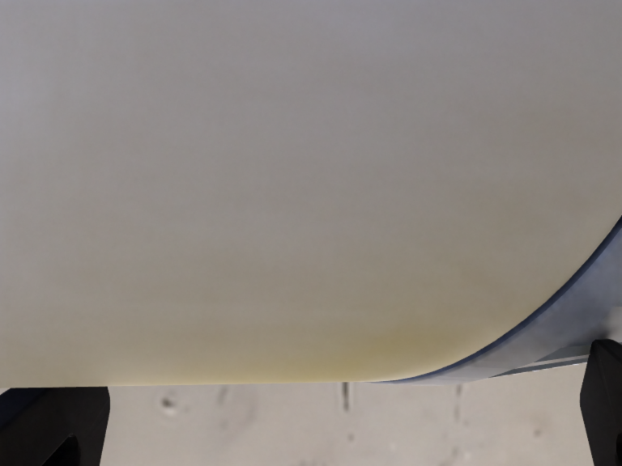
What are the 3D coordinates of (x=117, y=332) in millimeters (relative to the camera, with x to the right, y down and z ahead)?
(-18, 9, 65)

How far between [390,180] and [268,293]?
16 mm

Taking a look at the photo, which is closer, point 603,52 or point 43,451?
point 603,52

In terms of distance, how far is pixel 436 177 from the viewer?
6.3 centimetres

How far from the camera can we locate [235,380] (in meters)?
0.089

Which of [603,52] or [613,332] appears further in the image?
[613,332]

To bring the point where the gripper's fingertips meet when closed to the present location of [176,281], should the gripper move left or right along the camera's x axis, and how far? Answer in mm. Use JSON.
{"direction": "left", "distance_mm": 17}

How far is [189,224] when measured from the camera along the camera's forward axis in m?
0.056

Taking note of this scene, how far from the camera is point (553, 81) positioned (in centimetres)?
6.4

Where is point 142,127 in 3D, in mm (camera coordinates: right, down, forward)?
(-12, -7, 49)

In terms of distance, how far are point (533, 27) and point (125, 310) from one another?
0.043 m

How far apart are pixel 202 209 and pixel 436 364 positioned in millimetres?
53

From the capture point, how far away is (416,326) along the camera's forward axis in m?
0.081

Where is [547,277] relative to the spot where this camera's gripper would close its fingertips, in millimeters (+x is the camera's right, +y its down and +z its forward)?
(23, -18, -34)

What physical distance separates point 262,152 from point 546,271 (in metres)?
0.042

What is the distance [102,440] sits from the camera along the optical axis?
11.6cm

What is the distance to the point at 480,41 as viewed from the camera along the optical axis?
5.8 cm

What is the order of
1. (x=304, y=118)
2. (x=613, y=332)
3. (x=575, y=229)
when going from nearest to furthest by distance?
(x=304, y=118)
(x=575, y=229)
(x=613, y=332)

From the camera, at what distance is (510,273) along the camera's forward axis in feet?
0.258

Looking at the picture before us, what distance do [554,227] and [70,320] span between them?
0.165 ft

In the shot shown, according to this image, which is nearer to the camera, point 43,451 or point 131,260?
point 131,260

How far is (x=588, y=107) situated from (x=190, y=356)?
4.7 centimetres

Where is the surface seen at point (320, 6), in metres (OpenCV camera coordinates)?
(0.001, -0.016, 0.050)

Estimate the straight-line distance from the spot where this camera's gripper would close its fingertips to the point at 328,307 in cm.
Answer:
4.7

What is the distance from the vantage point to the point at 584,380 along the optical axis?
0.115 metres

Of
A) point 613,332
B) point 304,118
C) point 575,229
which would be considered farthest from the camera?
point 613,332
